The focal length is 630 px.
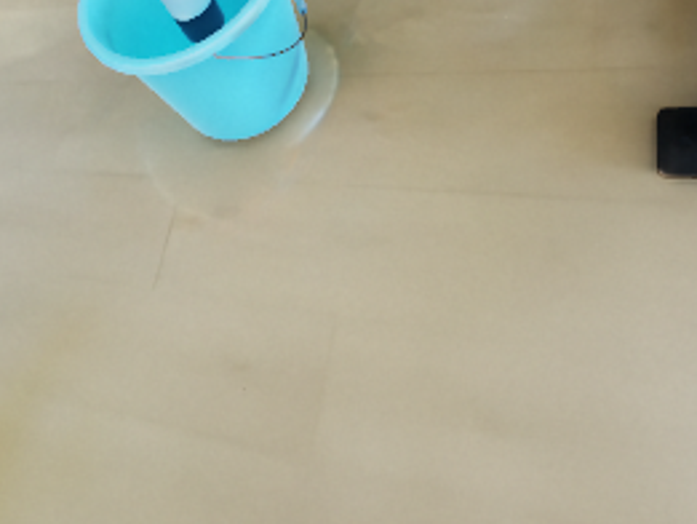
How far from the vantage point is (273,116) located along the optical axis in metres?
1.018

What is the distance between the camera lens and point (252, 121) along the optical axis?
1.000 m

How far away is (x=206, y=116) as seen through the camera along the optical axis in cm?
96.2

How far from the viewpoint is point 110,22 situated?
35.75 inches

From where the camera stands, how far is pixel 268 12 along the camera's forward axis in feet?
2.749

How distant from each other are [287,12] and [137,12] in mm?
265

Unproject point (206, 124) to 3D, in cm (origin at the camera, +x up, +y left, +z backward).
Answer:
(22.8, 23.9, -99.4)

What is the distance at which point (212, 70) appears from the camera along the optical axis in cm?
84.5

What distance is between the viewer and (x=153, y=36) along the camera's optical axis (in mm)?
1014

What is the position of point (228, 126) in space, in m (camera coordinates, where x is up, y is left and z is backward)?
(0.223, 0.205, -0.999)

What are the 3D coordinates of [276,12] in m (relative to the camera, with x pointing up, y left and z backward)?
(0.354, 0.109, -0.863)

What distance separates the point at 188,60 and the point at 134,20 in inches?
10.60

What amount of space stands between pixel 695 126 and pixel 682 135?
0.019 meters

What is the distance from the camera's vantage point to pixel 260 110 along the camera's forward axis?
98.3cm

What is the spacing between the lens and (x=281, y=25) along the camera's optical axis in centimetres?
89.2
